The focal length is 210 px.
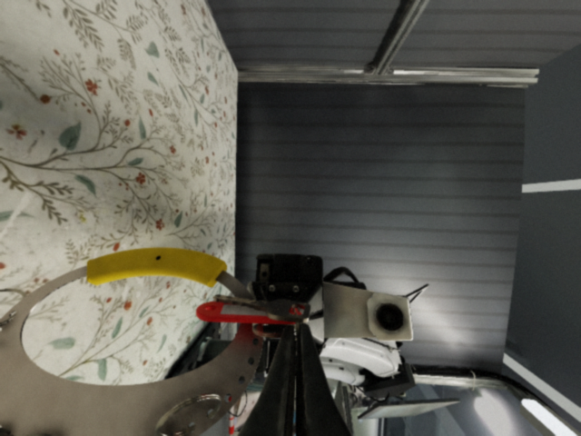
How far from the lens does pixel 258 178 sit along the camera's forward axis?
29.08 inches

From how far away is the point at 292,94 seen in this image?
28.38 inches

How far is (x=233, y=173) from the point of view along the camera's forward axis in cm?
66.7

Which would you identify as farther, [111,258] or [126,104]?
[126,104]

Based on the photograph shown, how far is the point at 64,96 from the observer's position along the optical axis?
191mm

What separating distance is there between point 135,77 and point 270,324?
13.43 inches

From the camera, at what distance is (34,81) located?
170 millimetres

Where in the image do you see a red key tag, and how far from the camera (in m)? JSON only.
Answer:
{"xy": [222, 313], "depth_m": 0.095}

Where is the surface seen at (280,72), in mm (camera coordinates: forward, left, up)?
(703, 35, 485)

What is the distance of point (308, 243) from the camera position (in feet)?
2.409

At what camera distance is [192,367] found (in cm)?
41.2

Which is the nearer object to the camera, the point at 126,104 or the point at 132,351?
the point at 126,104

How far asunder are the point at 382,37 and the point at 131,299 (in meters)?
0.798

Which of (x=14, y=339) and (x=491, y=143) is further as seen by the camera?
(x=491, y=143)

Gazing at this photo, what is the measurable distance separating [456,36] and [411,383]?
0.808 m

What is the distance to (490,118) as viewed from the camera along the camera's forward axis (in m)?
0.679

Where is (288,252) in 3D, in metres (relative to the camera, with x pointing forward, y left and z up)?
(0.740, 0.008, -0.122)

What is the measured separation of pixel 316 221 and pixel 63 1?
64.8cm
